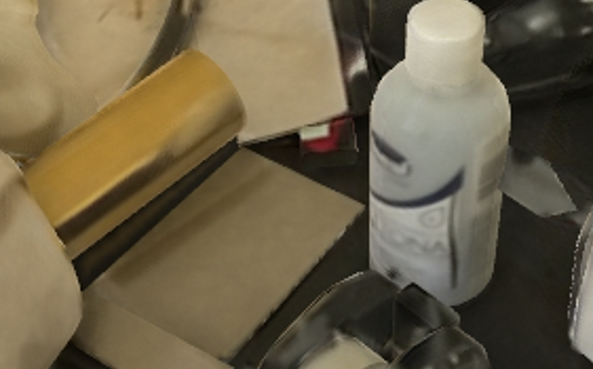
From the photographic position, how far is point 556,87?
18.88 inches

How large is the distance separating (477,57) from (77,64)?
20.4 cm

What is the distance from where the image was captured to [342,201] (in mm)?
436

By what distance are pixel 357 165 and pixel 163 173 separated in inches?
3.18

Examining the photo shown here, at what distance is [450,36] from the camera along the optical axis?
336 millimetres

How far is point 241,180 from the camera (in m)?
0.445

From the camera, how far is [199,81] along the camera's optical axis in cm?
41.1

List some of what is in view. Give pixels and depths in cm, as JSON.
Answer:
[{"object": "gold foil roll", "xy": [79, 180], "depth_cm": 39.0}]

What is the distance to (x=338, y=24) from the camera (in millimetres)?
484

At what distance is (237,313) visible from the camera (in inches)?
15.83

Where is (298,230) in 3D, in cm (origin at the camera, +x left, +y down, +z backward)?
(-0.1, 1.6, -42.7)

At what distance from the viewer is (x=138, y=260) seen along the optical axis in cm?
42.0

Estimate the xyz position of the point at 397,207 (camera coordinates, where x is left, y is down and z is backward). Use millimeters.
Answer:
(-30, 7, -373)
